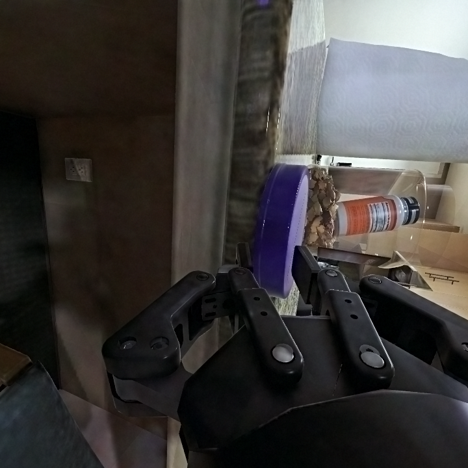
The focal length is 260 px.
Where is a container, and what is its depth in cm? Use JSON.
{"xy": [368, 199], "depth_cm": 30.5}
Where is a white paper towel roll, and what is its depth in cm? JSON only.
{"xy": [372, 101], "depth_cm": 39.9}
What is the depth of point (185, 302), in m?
0.104
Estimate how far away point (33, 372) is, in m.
0.443
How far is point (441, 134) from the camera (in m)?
0.394
